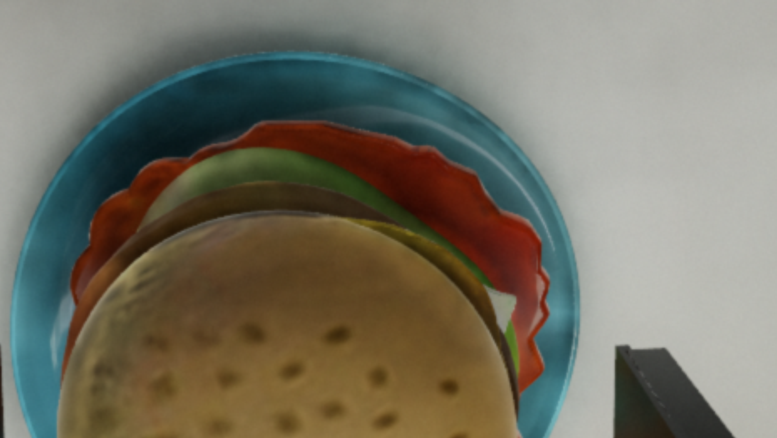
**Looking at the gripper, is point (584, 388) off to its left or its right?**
Right

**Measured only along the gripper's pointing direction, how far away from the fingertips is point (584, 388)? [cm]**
3.9 cm

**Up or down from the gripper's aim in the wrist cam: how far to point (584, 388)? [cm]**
Down 1.8 cm

